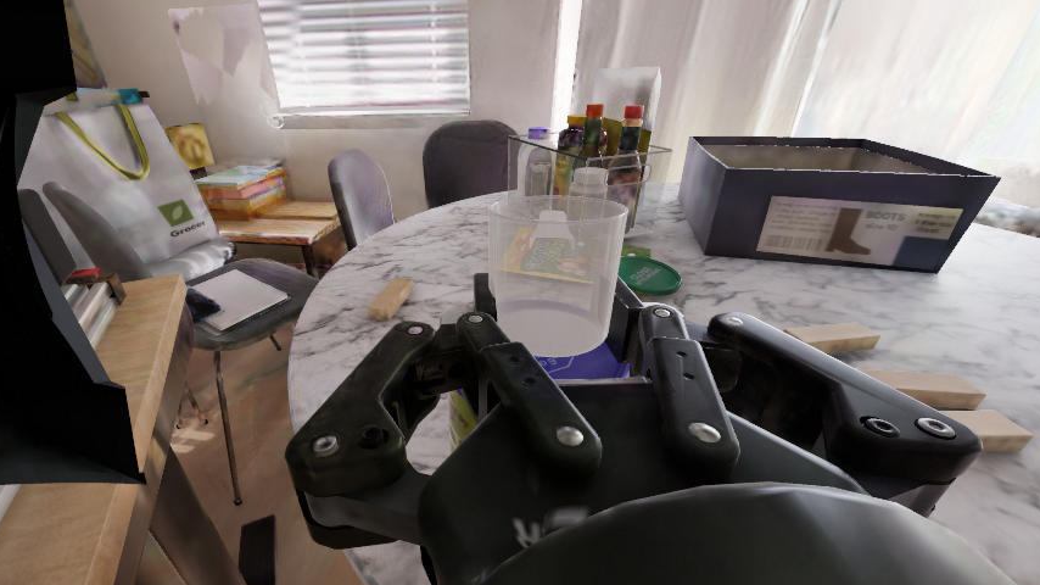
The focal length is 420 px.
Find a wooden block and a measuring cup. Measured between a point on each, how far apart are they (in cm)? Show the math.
Wooden block: pixel (381, 308), depth: about 45.0 cm
Measuring cup: pixel (563, 240), depth: about 12.3 cm
Offset in the image plane: about 11.6 cm
Depth offset = 45.0 - 12.3 = 32.7 cm
Straight-line distance = sqrt(offset in the image plane^2 + depth offset^2) = sqrt(11.6^2 + 32.7^2) = 34.7 cm
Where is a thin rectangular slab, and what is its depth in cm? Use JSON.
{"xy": [247, 296], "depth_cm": 112.1}
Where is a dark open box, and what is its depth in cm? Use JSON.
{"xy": [831, 183], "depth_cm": 50.3}
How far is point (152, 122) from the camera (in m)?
1.272
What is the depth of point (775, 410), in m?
0.111
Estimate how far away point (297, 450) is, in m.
0.083
